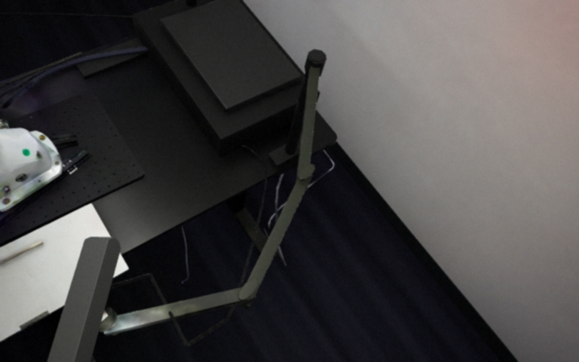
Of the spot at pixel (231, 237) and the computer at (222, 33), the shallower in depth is the computer at (222, 33).
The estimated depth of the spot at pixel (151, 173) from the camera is 1.19 m.
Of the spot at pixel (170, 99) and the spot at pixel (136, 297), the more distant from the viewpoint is the spot at pixel (136, 297).
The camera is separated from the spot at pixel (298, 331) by 1.93 m.
